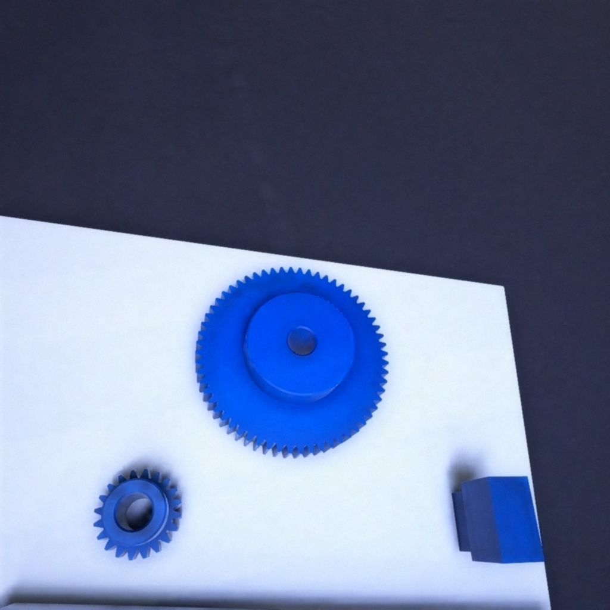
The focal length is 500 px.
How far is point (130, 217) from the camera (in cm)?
18.6
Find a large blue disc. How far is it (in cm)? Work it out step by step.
Pixel: (329, 391)
Edge pixels: (195, 362), (388, 362)
Span in pixels = 388 - 195 = 193 px
True span ≈ 6.2 cm
Distance from the camera = focal length × true span / span in pixels = 500 × 6.2 / 193 = 16.1 cm
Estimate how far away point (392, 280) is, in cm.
18.9
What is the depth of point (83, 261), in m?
0.17
